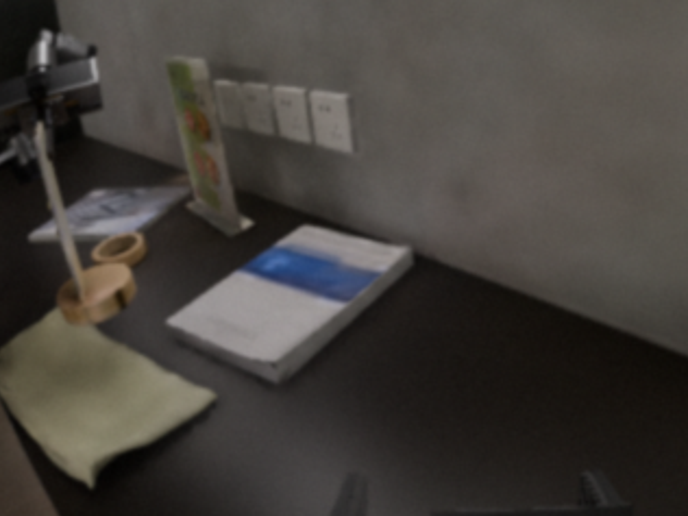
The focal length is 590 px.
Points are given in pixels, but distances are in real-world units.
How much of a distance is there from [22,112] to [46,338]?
323 mm

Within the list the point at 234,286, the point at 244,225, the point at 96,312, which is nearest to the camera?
the point at 96,312

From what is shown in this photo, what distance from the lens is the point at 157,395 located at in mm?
658

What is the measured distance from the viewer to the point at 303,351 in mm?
688

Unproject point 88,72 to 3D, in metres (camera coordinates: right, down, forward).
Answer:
(-0.344, -0.244, 0.713)

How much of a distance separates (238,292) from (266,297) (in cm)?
4.7

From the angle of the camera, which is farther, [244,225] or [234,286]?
[244,225]

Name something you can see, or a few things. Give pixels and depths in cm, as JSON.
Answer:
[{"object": "green menu", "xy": [197, 125], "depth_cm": 101.6}, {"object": "cream towel", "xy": [62, 388], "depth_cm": 70.1}, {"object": "white book", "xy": [305, 288], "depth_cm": 79.8}]

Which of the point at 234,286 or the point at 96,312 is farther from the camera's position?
the point at 234,286

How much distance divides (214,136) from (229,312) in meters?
0.34

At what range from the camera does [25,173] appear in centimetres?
100.9

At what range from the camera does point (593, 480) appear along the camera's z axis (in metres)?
0.17

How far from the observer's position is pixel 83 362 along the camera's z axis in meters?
0.74

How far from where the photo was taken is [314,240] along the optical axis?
915mm

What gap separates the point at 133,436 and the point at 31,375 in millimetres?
261

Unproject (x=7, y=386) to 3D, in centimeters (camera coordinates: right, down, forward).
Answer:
(-47.3, 16.6, 72.1)

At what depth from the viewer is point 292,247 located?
2.975 ft

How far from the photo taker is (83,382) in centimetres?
70.7
